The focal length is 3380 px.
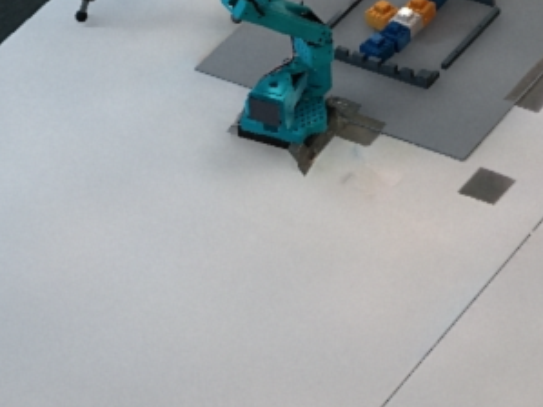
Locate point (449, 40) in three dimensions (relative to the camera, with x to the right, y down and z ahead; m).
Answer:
(0.232, -0.211, 4.386)

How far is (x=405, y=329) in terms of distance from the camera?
3.943m

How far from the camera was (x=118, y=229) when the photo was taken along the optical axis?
13.500 ft

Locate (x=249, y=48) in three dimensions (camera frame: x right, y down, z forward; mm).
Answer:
(-28, -202, 4394)

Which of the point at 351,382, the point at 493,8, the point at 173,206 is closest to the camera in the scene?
the point at 351,382

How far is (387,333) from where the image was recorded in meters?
3.939

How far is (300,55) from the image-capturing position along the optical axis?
4.220m

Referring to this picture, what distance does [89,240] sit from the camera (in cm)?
410.1

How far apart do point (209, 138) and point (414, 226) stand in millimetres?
316

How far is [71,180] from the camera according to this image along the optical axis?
4196 millimetres

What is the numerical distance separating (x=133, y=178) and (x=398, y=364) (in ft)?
1.594

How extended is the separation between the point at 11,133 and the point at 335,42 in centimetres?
44.4

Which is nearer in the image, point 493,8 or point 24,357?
point 24,357

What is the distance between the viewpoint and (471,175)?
4167 mm

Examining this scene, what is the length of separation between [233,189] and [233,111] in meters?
0.161

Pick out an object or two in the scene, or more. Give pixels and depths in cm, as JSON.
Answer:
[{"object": "grey baseplate", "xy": [464, 124], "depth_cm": 424.4}, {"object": "blue toy brick", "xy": [378, 44], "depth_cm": 434.3}]

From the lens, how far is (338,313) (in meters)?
3.972
